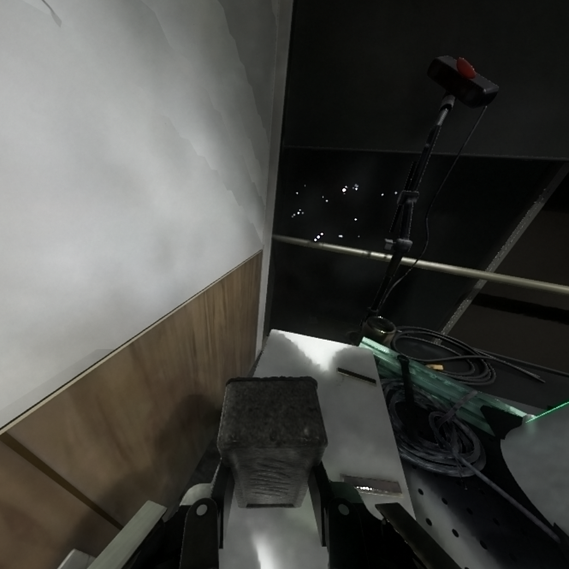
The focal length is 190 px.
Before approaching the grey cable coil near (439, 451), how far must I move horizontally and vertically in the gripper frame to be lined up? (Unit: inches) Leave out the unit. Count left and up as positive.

[-9.0, -4.1]

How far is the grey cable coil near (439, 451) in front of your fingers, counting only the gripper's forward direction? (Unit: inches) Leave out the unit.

5.5

